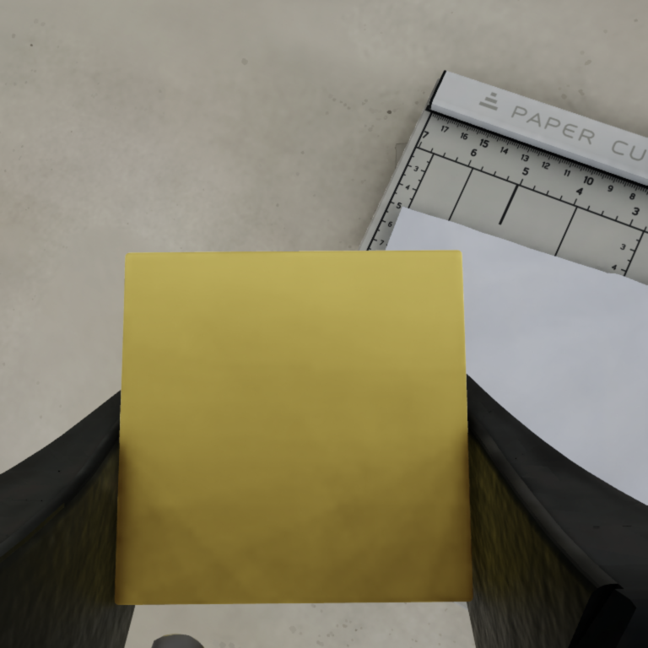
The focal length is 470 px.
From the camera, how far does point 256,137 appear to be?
0.278 meters

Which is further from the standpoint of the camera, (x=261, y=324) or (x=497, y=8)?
(x=497, y=8)

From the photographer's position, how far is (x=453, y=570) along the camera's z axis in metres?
0.079

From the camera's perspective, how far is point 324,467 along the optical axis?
80 mm

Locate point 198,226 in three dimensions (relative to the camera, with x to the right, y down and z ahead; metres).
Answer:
(-0.074, -0.058, 0.277)

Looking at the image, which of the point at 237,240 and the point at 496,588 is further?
the point at 237,240

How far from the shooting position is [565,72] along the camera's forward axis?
25.5cm

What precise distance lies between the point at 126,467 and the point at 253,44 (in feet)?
0.926

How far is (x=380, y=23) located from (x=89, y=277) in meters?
0.229

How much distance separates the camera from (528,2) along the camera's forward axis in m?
0.262

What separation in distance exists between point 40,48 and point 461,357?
1.179 feet

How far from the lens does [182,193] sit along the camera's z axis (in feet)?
0.921

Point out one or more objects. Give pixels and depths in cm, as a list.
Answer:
- yellow cube [285, 499]: 8.0 cm

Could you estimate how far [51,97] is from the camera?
0.302m

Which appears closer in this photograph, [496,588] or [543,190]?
[496,588]

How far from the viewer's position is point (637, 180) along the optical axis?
20.7cm

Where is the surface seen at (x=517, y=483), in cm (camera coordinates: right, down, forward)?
(2.7, 2.3, 6.6)

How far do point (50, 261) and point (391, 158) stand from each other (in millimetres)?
215
